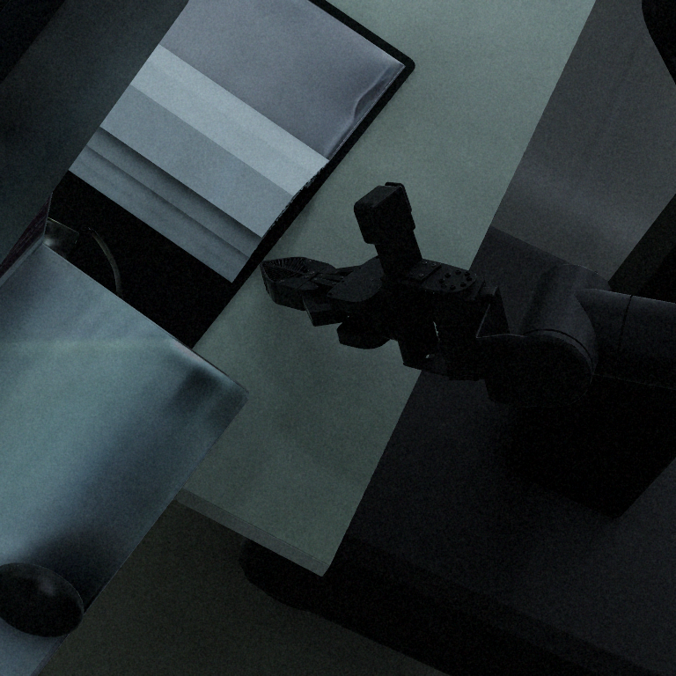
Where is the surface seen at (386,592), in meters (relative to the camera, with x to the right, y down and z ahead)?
(0.059, 0.305, 2.593)

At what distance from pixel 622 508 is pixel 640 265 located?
39.3 cm

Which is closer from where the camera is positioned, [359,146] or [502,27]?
[359,146]

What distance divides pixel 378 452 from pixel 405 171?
0.338m

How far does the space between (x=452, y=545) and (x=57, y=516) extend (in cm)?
93.4

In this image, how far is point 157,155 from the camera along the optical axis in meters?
2.100

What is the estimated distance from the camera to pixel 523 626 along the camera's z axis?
259.7 cm

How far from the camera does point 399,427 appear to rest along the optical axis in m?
2.682

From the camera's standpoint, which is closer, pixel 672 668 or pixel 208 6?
pixel 208 6

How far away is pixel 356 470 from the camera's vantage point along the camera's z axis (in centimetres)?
204.0

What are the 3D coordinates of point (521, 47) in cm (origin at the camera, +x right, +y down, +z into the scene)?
(20.2, -32.0, 237.9)

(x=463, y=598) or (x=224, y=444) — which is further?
(x=463, y=598)

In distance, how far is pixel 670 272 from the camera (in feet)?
7.578

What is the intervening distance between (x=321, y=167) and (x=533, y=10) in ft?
1.246

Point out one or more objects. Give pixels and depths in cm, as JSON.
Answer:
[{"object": "black mouse", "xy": [21, 604], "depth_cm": 168.7}]

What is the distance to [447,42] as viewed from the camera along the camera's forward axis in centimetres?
234.9

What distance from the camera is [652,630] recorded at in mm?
2643

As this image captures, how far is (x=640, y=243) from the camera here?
2.480 m
